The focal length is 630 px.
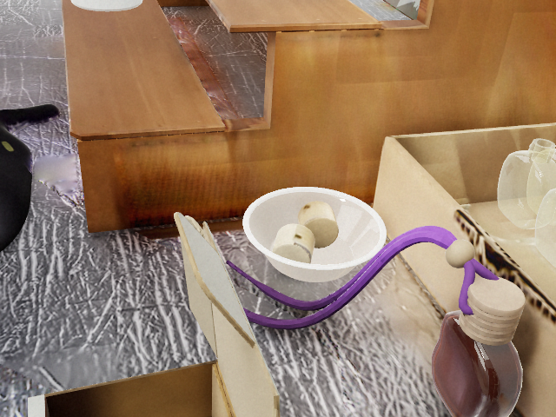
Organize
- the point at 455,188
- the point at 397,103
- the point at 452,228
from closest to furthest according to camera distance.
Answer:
the point at 452,228 → the point at 397,103 → the point at 455,188

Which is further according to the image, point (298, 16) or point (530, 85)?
point (530, 85)

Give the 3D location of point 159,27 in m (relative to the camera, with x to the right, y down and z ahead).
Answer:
(-0.081, -0.124, 0.432)

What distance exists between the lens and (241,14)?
299 mm

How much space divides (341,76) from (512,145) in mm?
110

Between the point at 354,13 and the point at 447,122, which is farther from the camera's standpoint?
the point at 447,122

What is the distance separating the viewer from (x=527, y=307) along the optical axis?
0.751ft

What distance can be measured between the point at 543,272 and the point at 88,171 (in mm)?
229

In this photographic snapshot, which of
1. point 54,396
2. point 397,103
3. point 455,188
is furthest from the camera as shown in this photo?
point 455,188

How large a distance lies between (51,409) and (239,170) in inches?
6.23

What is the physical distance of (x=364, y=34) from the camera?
0.999 feet

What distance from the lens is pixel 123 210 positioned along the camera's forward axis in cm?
32.0

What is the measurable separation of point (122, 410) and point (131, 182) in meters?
0.13

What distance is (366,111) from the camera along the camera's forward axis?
32.8cm

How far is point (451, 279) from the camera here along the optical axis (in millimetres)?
278

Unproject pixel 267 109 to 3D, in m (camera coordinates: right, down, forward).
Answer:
(-0.006, -0.050, 0.320)

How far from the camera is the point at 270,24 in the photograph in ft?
0.95

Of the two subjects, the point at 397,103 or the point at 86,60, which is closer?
the point at 397,103

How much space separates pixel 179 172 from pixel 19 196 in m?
0.09

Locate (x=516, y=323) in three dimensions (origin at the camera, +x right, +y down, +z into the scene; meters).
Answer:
(0.081, 0.039, 0.214)

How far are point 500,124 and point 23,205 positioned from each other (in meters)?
0.27

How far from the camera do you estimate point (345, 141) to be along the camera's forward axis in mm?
335

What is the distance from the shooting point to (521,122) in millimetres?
362
